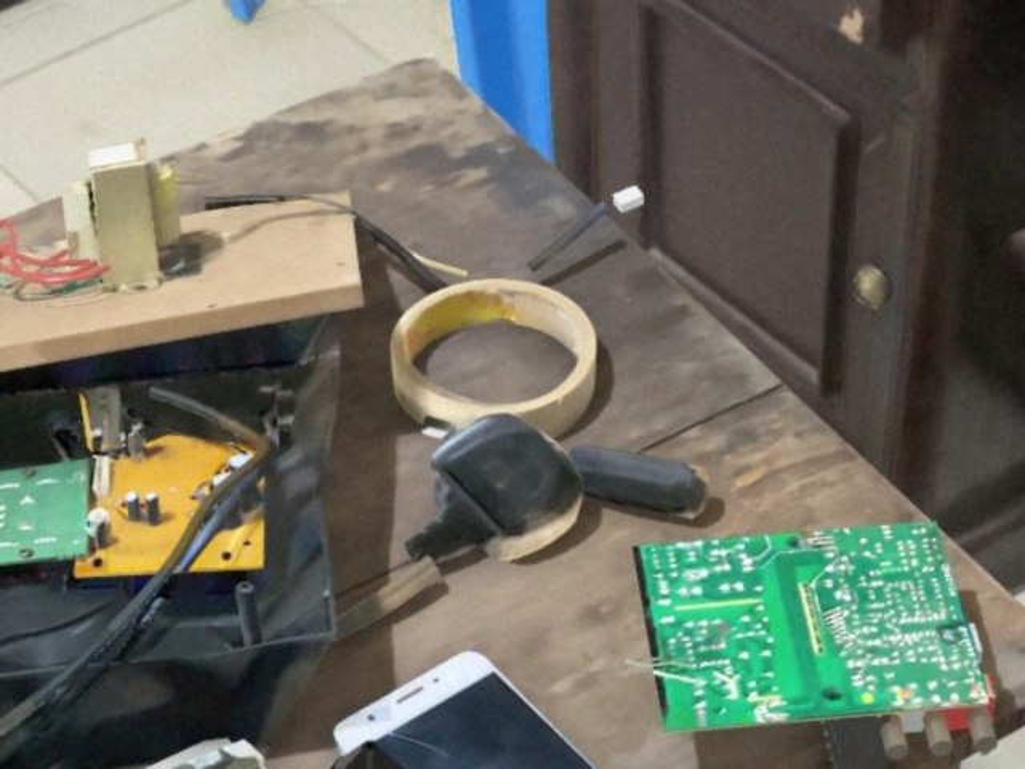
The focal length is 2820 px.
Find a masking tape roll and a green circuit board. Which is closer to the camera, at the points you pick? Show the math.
Masking tape roll: pixel (503, 292), depth ≈ 122.7 cm
Green circuit board: pixel (782, 636), depth ≈ 104.3 cm
Comparison: 104.3 < 122.7
Closer: green circuit board
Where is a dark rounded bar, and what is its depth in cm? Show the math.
Location: (647, 487)
Edges: (576, 469), (709, 495)
Apparent span = sqrt((709 - 576)^2 + (495 - 469)^2) = 136 px
Real span ≈ 5.5 cm
Depth = focal length * real span / apparent span = 2820 * 5.5 / 136 = 114.0 cm
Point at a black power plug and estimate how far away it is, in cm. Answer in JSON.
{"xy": [518, 505], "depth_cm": 112.5}
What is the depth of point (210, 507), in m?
1.073
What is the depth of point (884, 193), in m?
1.578
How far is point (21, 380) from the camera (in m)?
1.163
